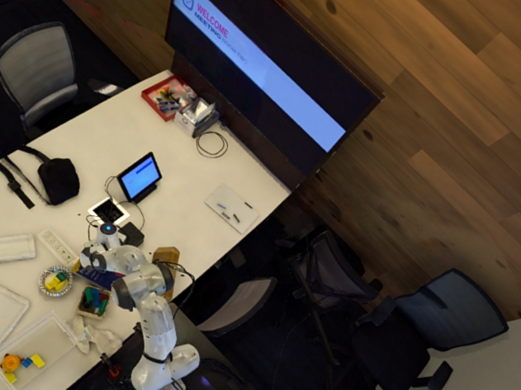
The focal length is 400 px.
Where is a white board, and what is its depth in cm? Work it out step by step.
Position in the image: (243, 209)
Endpoints: (213, 193), (250, 224)
Size in pixels = √((250 - 213)² + (224 - 193)²) = 48 px
Physical size ≈ 29.4 cm
Distance from the camera = focal length · physical size / size in pixels = 400 · 29.4 / 48 = 245.0 cm
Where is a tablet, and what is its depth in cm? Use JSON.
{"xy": [131, 177], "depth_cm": 218.1}
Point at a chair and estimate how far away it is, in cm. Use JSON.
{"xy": [49, 61], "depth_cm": 237.8}
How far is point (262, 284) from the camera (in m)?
2.143
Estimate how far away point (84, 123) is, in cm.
239.1
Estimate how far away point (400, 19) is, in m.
1.911
